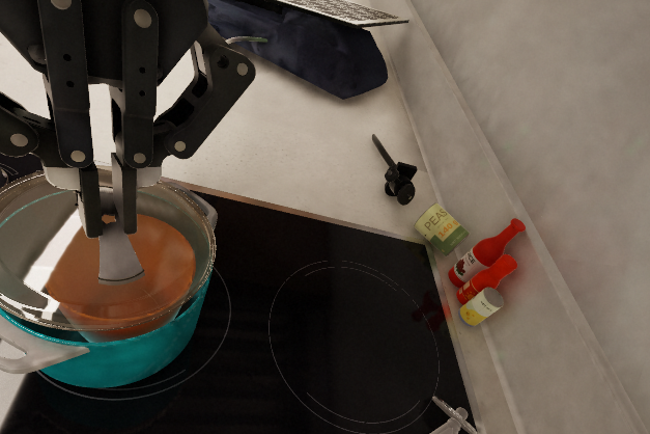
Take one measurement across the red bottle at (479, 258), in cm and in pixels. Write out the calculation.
True size ≈ 10.8 cm
Opposite edges: (453, 284), (520, 220)
Size in pixels = √((520 − 453)² + (284 − 220)²) = 93 px
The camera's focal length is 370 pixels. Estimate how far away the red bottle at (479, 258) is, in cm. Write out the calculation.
Distance from the camera = focal length × true size / size in pixels = 370 × 10.8 / 93 = 43.0 cm
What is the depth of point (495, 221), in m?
0.45
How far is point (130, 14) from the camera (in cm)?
13.5
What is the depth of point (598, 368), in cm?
30.5
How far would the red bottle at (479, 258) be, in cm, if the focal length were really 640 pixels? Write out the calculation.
Distance from the camera = focal length × true size / size in pixels = 640 × 10.8 / 93 = 74.3 cm
